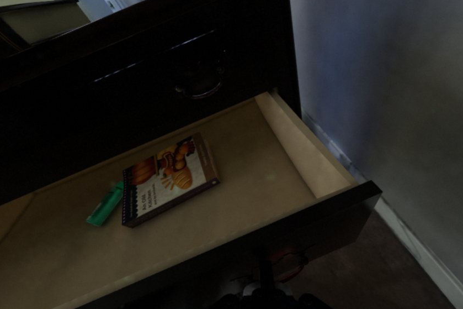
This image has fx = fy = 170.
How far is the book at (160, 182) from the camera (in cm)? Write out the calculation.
True size ≈ 20.4 cm
Edge pixels: (122, 202), (212, 156)
Size in the image = sqrt((212 - 122)^2 + (202 - 156)^2) = 101 px
Depth = focal length * true size / size in the image = 170 * 20.4 / 101 = 34.3 cm
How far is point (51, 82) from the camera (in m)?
0.192
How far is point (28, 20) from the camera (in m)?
0.157
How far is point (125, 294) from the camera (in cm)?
13.3
